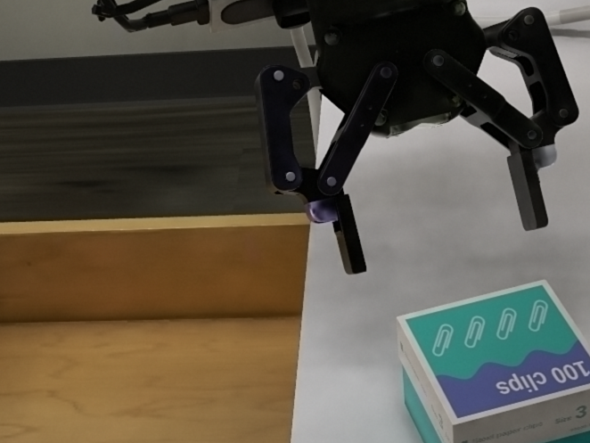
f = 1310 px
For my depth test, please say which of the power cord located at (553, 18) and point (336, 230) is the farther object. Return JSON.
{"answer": "power cord located at (553, 18)"}
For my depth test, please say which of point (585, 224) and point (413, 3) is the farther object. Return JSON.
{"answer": "point (585, 224)"}
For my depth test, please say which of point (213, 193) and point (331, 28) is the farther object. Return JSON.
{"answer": "point (213, 193)"}
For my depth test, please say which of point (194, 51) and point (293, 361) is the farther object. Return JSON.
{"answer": "point (194, 51)"}
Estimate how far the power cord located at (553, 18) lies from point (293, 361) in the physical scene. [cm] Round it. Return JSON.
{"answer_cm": 29}
